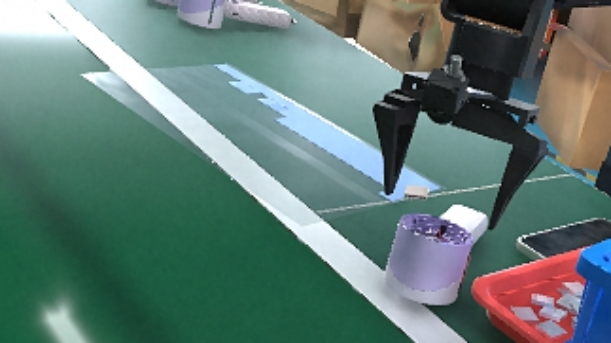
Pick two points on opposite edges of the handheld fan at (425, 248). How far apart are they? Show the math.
True span ≈ 6.7 cm
Opposite edges: (393, 235), (467, 265)
Apparent span = √((467 − 393)² + (265 − 235)²) = 80 px
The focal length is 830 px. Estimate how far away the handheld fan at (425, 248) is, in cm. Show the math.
Depth = focal length × true span / apparent span = 830 × 6.7 / 80 = 69.5 cm
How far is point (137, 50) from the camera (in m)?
1.099
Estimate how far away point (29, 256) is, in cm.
64.5
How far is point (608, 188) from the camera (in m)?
1.413
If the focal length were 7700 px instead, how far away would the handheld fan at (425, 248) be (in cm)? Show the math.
Depth = focal length × true span / apparent span = 7700 × 6.7 / 80 = 644.9 cm
